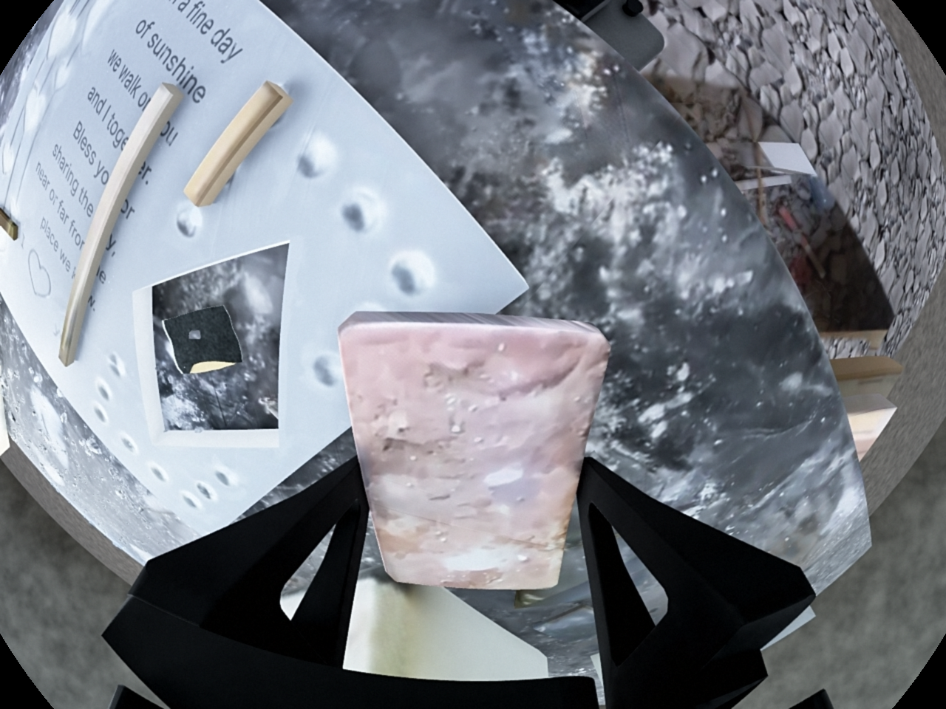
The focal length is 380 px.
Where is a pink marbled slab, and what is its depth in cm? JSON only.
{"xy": [502, 448], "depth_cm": 9.9}
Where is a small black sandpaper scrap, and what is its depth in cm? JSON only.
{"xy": [223, 351], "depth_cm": 13.5}
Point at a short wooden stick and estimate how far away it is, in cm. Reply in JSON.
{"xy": [269, 92], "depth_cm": 7.9}
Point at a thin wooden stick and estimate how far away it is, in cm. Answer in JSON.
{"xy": [89, 258], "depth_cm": 9.6}
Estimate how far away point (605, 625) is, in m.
0.08
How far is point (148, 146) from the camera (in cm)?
8.5
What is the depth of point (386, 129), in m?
0.10
